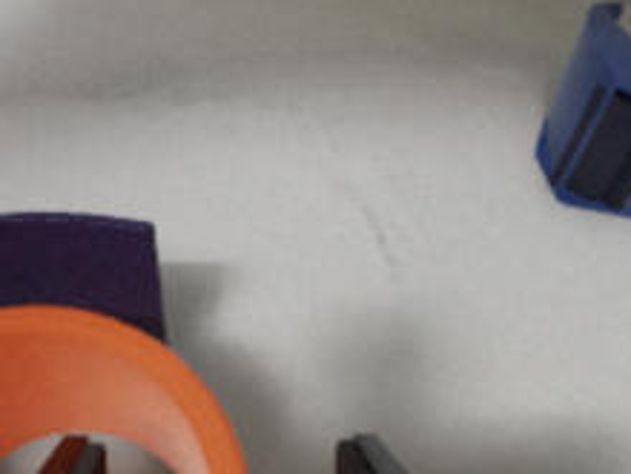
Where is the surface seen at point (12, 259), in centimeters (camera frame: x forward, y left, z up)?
(9.5, 6.0, -0.3)

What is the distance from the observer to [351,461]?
7.4cm

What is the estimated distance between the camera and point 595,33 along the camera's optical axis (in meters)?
0.21

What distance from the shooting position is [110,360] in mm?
86

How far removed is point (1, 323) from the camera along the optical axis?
80 millimetres

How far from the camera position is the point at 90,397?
101mm

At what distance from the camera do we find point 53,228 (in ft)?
0.30

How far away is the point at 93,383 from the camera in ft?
0.31

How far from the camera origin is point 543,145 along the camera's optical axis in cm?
23.5

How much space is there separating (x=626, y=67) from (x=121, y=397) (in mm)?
214

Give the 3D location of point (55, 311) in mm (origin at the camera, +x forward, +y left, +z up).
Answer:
(84, 45, -12)
